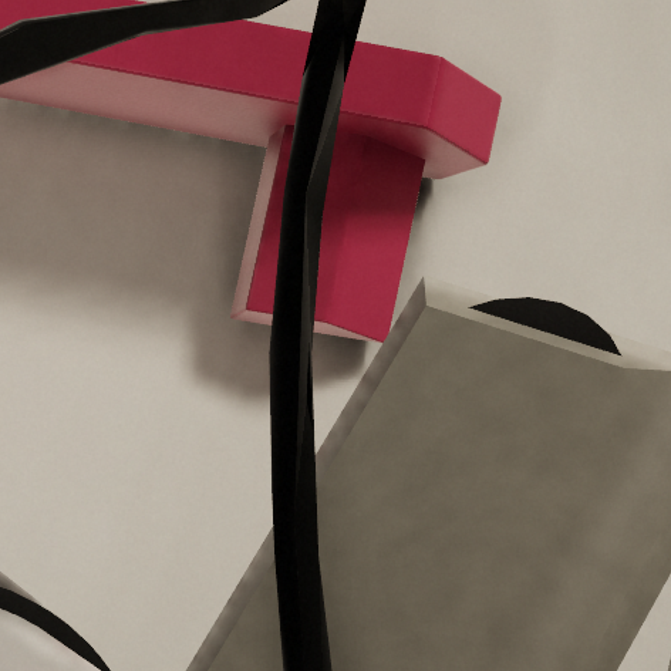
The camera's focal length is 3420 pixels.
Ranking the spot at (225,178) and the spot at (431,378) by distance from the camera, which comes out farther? The more distant is the spot at (225,178).
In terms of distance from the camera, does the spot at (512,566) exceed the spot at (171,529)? no
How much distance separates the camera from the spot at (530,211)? The camera is 694mm from the spot at (530,211).
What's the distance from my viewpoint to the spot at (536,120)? Roughly 704mm from the viewpoint.
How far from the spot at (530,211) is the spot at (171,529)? Close to 101mm.
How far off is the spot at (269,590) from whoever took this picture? Roughly 373mm.
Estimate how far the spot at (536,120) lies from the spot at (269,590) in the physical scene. About 343mm, straight-line.
